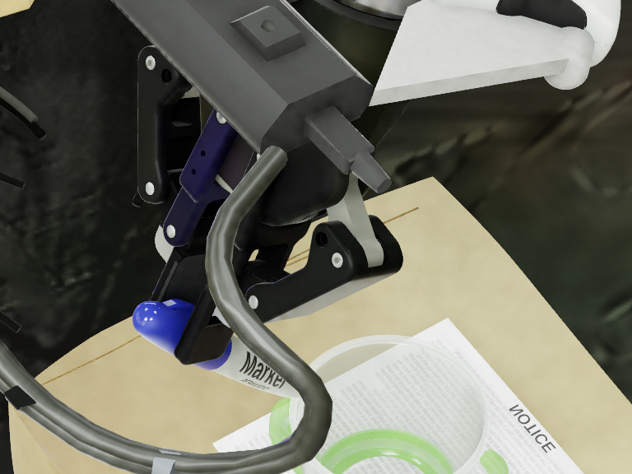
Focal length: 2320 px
Q1. Is it the point at (614, 420) or the point at (457, 85) that's farther from the camera?
A1. The point at (614, 420) is more distant.

Q2. how far away is the point at (21, 97) from the camera in this shot
Give it in inches.
A2. Looks like 87.3 in.

Q3. Compared with the point at (423, 131), is the point at (181, 7) closer to the camera? Yes or no?
A3. Yes

Q4. Could you estimate how far the point at (220, 291) is from the camera? Give it in inches.
A4. 25.9 in.

Q5. From where this photo was taken, how far away is the point at (404, 54)? Give it in inches.
A5. I'd say 28.8 in.

